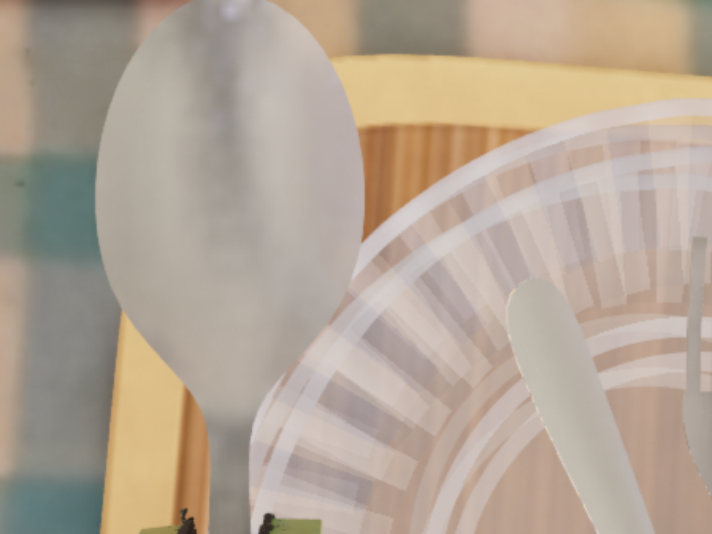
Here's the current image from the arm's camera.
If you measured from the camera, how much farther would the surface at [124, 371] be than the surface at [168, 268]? Around 0.103m
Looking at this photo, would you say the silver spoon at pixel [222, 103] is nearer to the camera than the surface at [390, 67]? Yes
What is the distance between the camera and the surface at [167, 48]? Around 0.120m
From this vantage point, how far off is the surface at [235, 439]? Around 0.119m
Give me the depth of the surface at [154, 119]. Around 0.121m
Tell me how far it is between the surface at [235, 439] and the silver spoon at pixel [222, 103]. Around 0.049m
